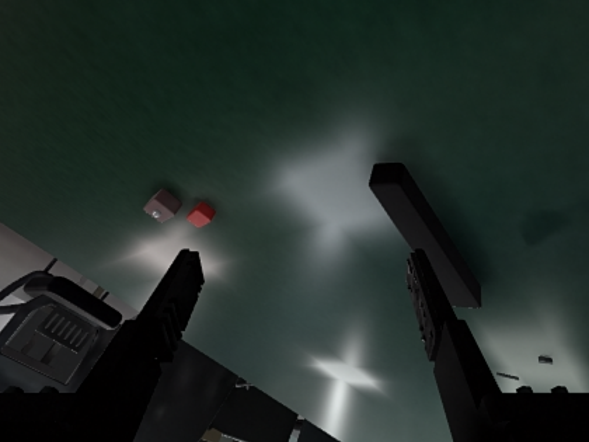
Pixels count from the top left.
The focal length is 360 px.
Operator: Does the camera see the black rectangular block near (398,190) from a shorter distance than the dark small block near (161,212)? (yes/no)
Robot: yes
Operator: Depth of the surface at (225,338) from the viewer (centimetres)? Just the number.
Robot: 54.4
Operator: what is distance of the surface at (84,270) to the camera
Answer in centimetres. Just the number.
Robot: 50.3
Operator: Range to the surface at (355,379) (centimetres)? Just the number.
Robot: 50.5
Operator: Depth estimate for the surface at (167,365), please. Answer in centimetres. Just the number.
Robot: 154.8
